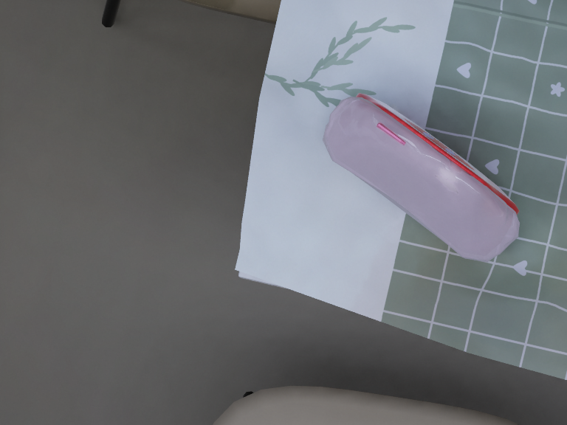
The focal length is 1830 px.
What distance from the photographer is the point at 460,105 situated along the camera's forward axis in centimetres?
189.0

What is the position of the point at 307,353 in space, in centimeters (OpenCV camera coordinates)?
(3.5, 20.3, 263.8)

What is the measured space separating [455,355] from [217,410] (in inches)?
13.83

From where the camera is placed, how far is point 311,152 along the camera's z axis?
1.90m

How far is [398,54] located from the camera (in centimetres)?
190.0

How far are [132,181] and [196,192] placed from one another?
0.310 ft

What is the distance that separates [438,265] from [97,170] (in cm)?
91.7

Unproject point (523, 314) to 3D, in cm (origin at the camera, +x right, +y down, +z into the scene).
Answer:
(24.5, 10.4, 186.2)

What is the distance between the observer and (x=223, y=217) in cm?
266.2

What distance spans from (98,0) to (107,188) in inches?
11.01

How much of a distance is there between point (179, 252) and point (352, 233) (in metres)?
0.81

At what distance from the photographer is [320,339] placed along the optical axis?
263.9 cm

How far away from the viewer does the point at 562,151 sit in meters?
1.88

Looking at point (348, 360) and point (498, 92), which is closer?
point (498, 92)

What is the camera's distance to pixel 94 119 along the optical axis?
105.75 inches

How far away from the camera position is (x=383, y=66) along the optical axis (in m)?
1.90

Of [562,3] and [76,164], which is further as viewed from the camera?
[76,164]

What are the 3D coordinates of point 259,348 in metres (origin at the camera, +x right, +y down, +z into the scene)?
(-0.035, 0.197, 2.643)

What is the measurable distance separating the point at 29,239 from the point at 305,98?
884 millimetres

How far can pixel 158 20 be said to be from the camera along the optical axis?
2693 mm
